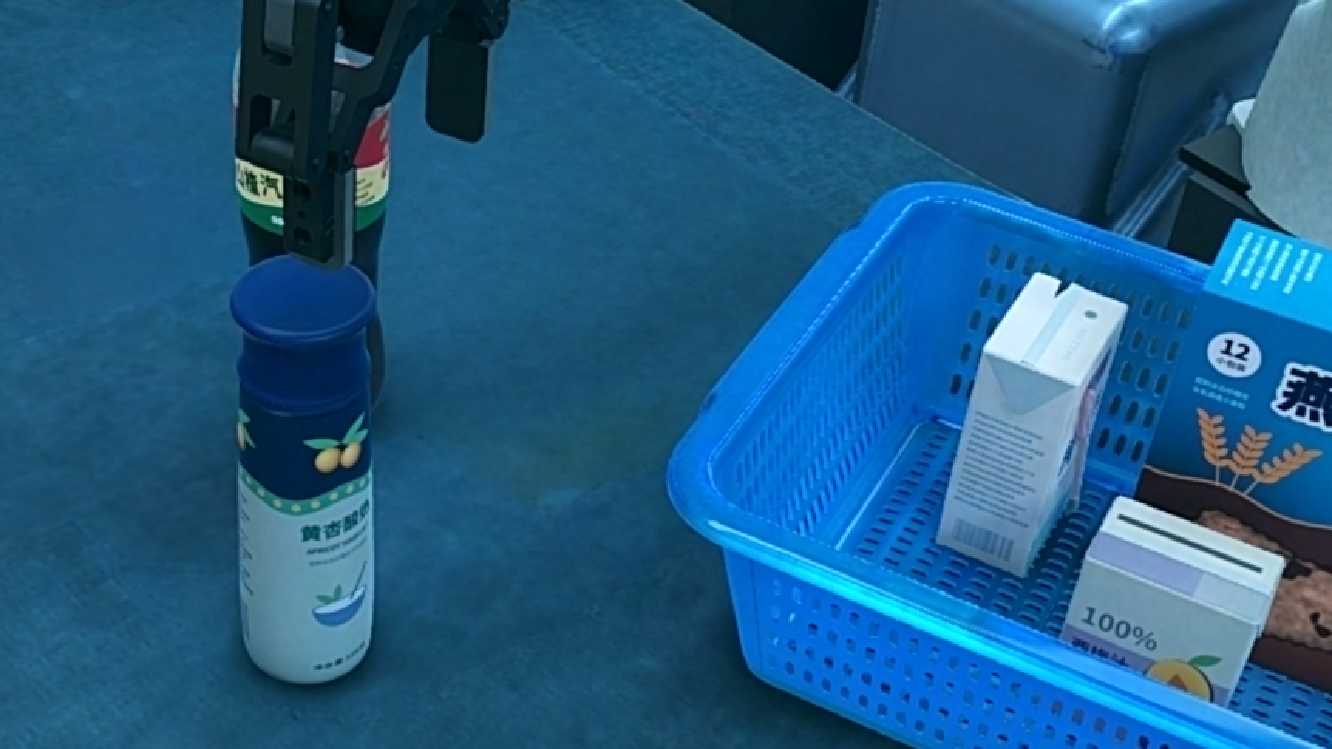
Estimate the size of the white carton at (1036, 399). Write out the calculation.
Real span ~ 12.2 cm
Edge pixels: (995, 566), (1067, 281)
Span in pixels = sqrt((1067 - 995)**2 + (566 - 281)**2) = 294 px
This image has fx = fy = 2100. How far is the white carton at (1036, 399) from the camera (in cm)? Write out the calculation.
Depth = focal length * real span / span in pixels = 2100 * 12.2 / 294 = 87.1 cm
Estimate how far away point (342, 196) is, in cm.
63.7
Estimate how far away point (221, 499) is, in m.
0.890
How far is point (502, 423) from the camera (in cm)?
93.9
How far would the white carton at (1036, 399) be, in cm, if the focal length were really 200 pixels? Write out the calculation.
Depth = focal length * real span / span in pixels = 200 * 12.2 / 294 = 8.3 cm
